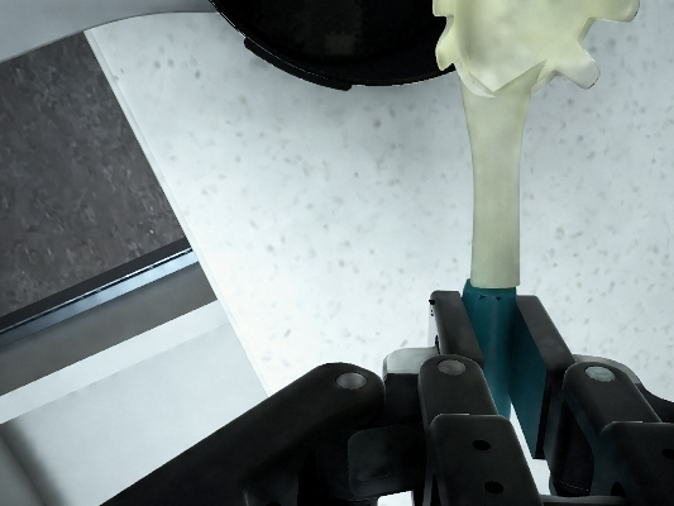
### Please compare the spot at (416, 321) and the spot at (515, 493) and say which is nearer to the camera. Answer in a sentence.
Between the spot at (416, 321) and the spot at (515, 493), the one more in the foreground is the spot at (515, 493).

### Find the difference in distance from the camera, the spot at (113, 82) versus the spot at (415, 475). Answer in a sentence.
With the spot at (415, 475) set to zero depth, the spot at (113, 82) sits at 13.4 cm.

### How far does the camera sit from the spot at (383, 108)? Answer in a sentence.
The depth of the spot at (383, 108) is 27.7 cm.

